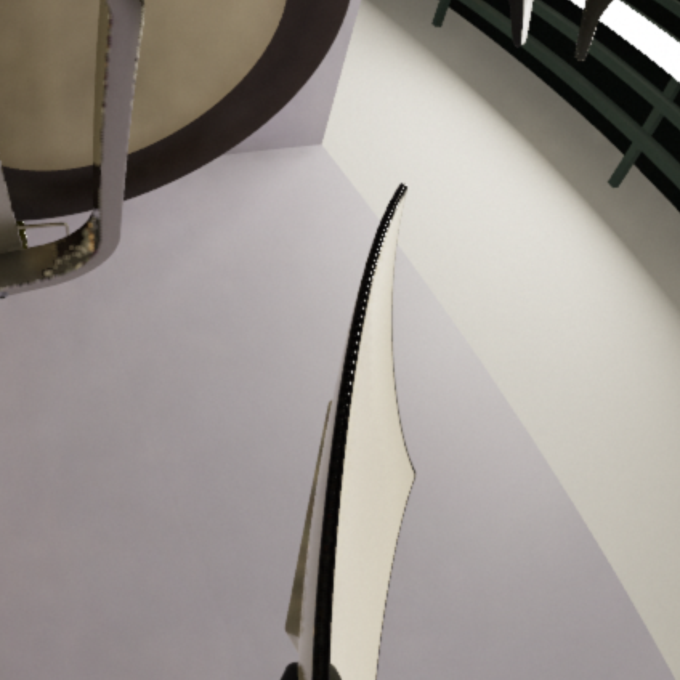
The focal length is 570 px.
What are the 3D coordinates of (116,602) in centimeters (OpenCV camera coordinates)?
(-20.0, 24.2, 45.6)

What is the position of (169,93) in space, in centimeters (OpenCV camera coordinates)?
(-8.9, -13.0, 27.2)

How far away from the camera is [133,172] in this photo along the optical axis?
0.307m

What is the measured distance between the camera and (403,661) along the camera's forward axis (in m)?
0.481

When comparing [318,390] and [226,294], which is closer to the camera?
[318,390]

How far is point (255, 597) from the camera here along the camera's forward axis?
1.612ft

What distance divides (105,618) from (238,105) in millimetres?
440

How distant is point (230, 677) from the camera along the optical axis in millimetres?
439

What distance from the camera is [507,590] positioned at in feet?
1.794

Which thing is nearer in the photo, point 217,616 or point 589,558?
point 217,616

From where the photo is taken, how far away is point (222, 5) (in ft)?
0.758

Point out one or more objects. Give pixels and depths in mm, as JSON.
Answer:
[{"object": "white square plate", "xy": [360, 526], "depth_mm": 269}]

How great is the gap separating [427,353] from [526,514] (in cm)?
23.6

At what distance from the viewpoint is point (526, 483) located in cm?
63.4

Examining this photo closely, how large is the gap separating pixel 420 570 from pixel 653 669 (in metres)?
0.317

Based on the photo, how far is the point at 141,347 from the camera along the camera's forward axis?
0.628 metres

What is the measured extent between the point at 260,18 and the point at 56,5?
10.7 centimetres

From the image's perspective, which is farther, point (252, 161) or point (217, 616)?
point (252, 161)
